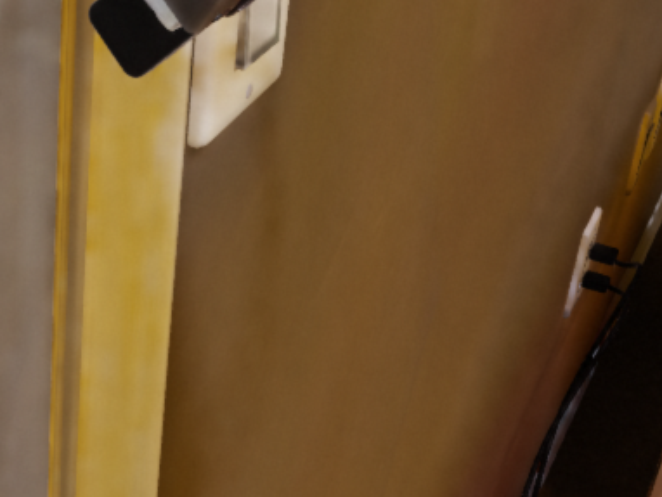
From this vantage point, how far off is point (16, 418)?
around 49.4 centimeters

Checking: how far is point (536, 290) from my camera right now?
around 160.1 centimeters

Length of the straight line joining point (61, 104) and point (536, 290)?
around 117.9 centimeters

